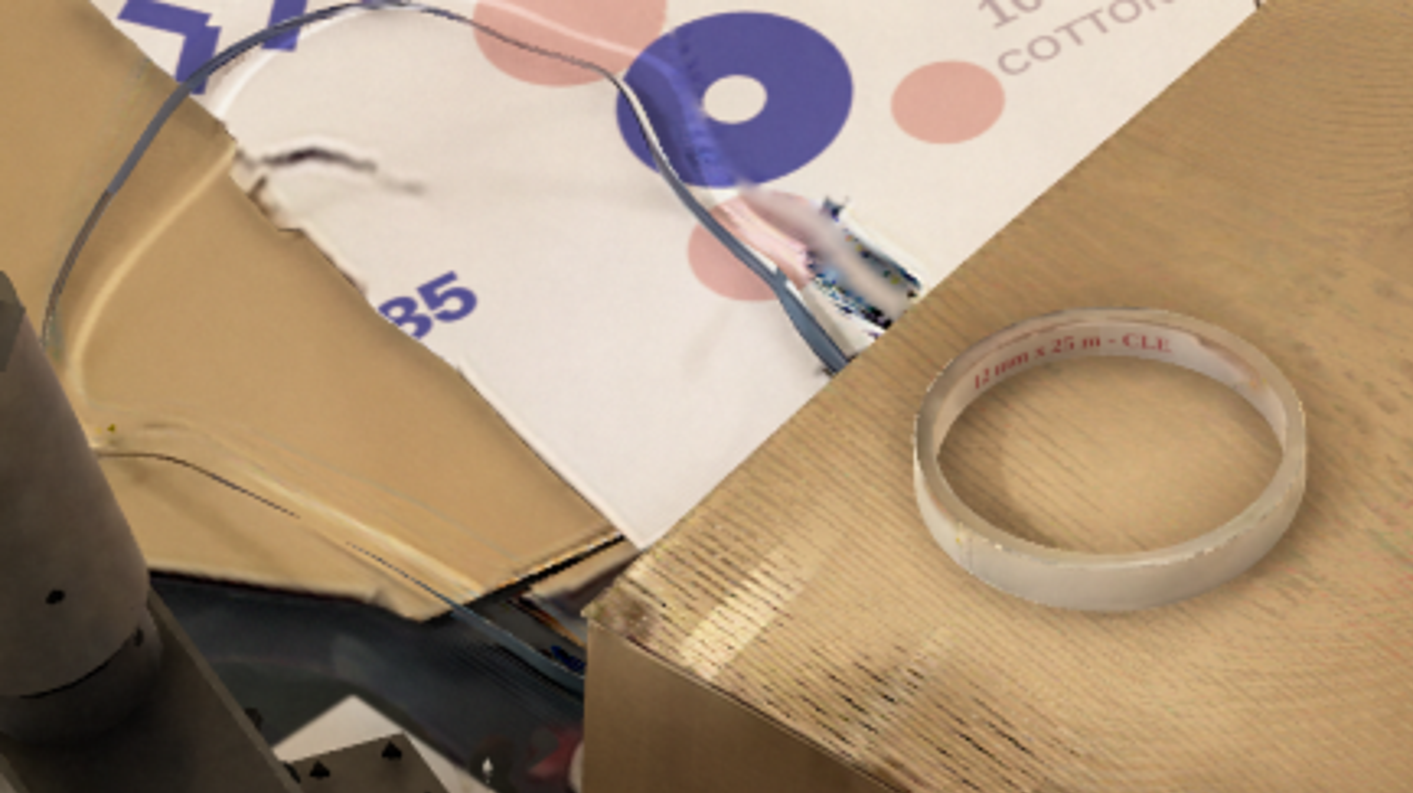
[request] 0.1 metres wide hole, the clear tape roll pass or not
(yes/no)
[reply] yes
